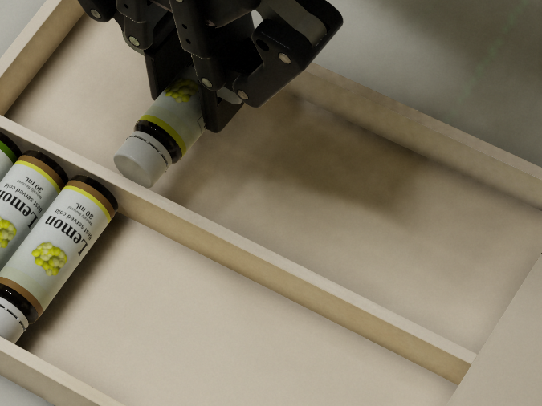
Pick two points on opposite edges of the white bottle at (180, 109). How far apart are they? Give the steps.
True span ≈ 2.3 cm
Edge pixels: (161, 93), (204, 130)
Span in the image = √((204 − 161)² + (130 − 93)²) = 57 px
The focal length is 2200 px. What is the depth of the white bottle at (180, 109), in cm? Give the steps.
Depth = focal length × true span / span in the image = 2200 × 2.3 / 57 = 88.8 cm
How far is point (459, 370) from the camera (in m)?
0.844
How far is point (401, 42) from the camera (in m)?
0.951
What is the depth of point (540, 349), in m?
0.834
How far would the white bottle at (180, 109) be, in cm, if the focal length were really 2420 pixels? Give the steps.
Depth = focal length × true span / span in the image = 2420 × 2.3 / 57 = 97.6 cm
